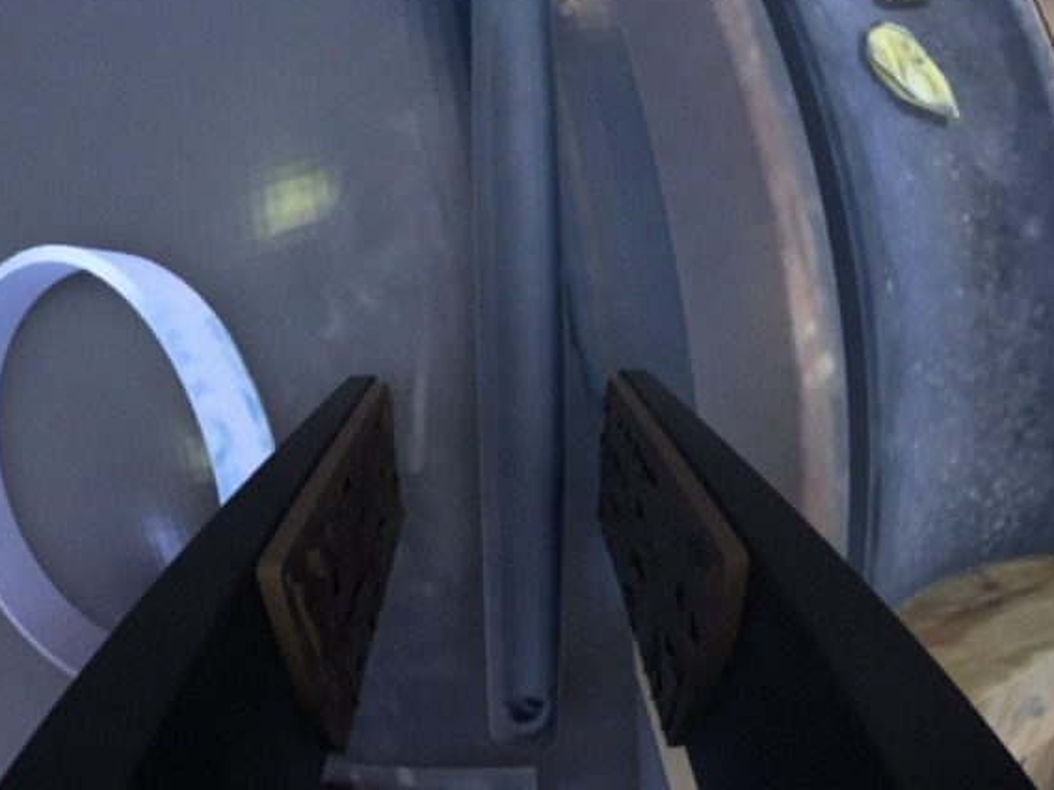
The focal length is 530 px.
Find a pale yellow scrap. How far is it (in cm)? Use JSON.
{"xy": [906, 64], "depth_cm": 4.8}
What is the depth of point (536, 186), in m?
0.074
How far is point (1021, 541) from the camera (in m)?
0.059
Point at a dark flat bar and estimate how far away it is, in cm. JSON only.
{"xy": [504, 116], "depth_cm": 7.2}
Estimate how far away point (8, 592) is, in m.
0.092
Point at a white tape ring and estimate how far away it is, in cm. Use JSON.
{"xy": [205, 376], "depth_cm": 7.9}
